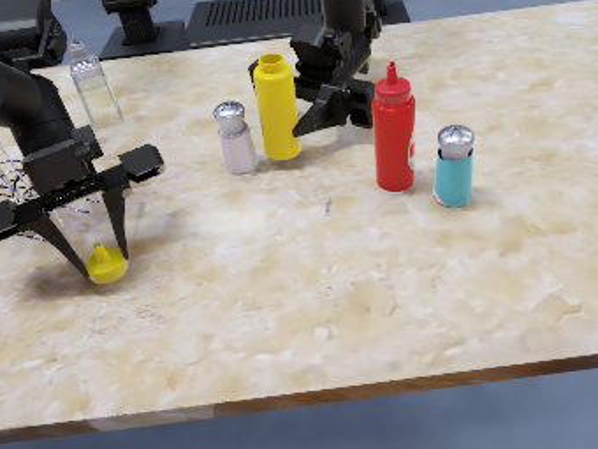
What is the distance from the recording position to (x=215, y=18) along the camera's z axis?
1.318m

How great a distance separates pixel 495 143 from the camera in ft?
2.234

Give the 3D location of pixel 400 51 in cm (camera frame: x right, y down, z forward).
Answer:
(17.2, -29.1, 89.1)

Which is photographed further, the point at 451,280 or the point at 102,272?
the point at 102,272

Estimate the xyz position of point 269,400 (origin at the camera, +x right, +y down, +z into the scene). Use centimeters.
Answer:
(-2.3, 14.9, 48.0)

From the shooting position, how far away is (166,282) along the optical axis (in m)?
0.587

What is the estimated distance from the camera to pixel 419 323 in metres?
0.506

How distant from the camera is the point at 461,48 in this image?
0.873m

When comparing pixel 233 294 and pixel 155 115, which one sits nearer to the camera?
pixel 233 294

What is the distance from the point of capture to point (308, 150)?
0.723 m

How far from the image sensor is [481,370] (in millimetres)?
465

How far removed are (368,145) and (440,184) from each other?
14.9 cm

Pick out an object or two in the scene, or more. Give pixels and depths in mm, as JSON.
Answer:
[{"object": "clear seasoning bottle", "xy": [101, 120], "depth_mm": 815}, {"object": "teal seasoning bottle", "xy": [454, 176], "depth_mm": 576}, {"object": "yellow mustard squeeze bottle", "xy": [269, 69], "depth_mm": 614}, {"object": "red ketchup squeeze bottle", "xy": [391, 175], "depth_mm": 622}, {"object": "white seasoning bottle", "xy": [241, 148], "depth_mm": 676}]

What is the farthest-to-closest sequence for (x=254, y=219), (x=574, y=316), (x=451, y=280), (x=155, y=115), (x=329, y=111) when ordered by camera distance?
(x=155, y=115), (x=329, y=111), (x=254, y=219), (x=451, y=280), (x=574, y=316)

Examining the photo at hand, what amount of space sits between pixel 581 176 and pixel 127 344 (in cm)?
52.5

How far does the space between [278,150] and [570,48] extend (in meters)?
0.517

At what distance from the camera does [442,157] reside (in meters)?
0.579

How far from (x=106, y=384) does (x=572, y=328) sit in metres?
0.419
